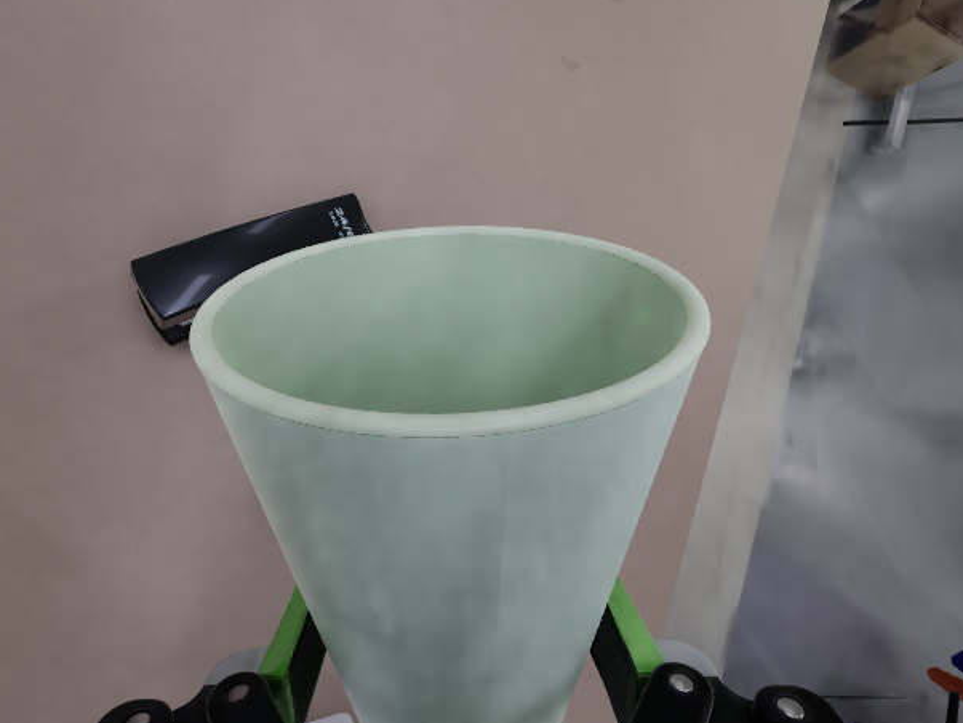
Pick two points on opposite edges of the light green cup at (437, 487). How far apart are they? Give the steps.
Real span: about 7.0 cm
Endpoints: (216, 403), (623, 558)
Span in pixels = sqrt((623 - 216)^2 + (558 - 403)^2) = 436 px
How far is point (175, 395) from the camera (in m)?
0.269
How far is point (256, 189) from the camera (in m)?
0.275
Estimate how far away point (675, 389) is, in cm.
6.9
